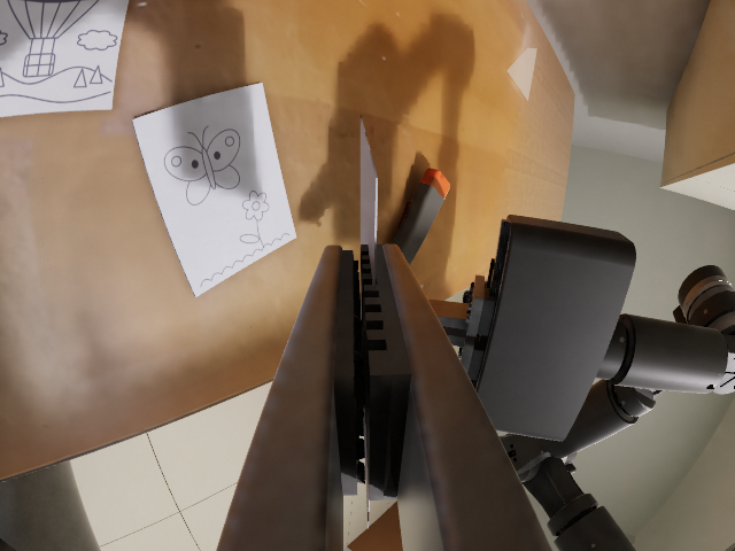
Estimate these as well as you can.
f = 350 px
From where the picture was taken, the off-white scrap seen at (x=524, y=67) is about 57.4 cm away.
Relative to the camera, the spot at (x=727, y=333) sits at a depth of 16.0 cm.
From where the picture was taken, the spot at (x=593, y=312) is about 16.4 cm away.
Relative to the camera, the spot at (x=90, y=536) sits at a depth of 27.4 cm.
